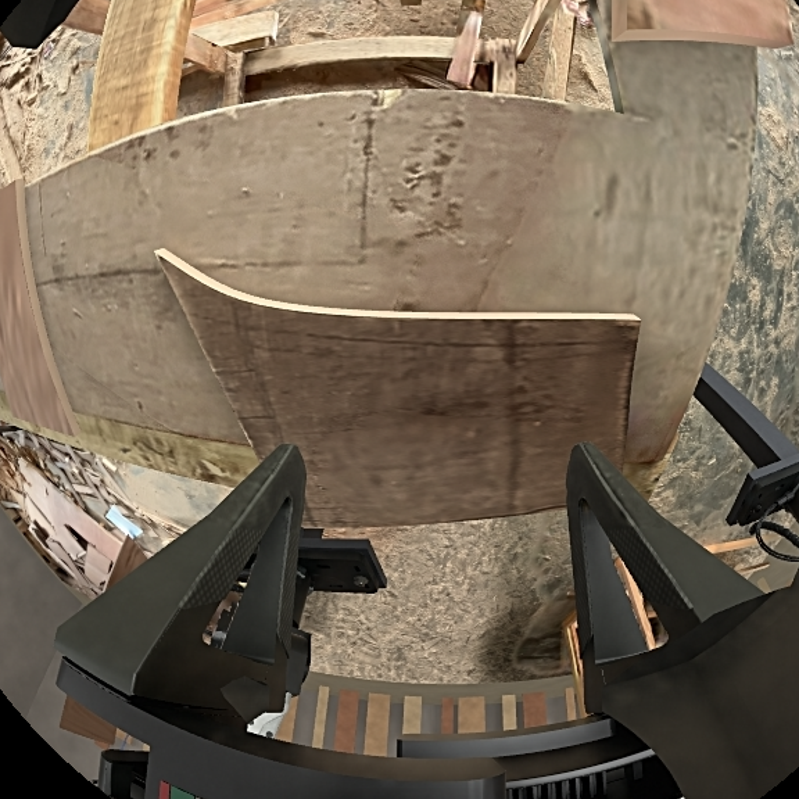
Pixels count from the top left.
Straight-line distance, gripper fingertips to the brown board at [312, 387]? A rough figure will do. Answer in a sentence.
The Euclidean distance from the gripper fingertips to the brown board at [312, 387] is 10 cm.

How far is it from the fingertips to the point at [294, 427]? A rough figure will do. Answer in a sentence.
The distance from the fingertips to the point at [294, 427] is 12 cm.

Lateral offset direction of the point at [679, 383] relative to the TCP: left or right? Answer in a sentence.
Aligning the TCP with the point at [679, 383] requires a shift to the right.

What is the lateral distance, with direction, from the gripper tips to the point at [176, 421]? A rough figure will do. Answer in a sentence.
Measured left/right from the fingertips, the point at [176, 421] sits 17 cm left.

